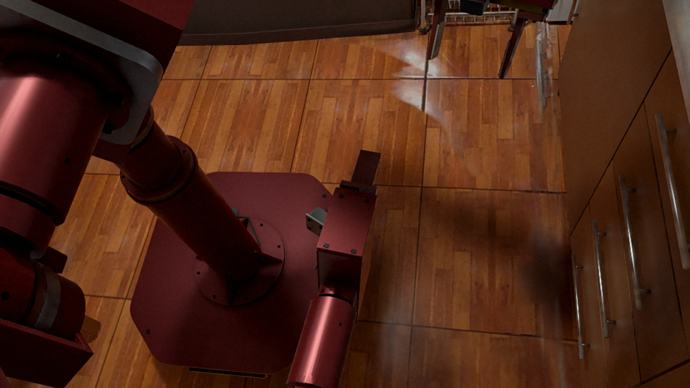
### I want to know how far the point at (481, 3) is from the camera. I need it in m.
It's 0.49 meters away.

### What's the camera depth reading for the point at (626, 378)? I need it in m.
That's 0.94 meters.

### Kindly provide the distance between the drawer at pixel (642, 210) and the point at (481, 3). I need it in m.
0.60 meters

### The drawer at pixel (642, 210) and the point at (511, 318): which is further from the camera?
The point at (511, 318) is deeper.

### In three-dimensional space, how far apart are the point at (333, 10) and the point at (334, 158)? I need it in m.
I'd say 0.60 meters.

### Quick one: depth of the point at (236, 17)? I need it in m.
2.02 meters.

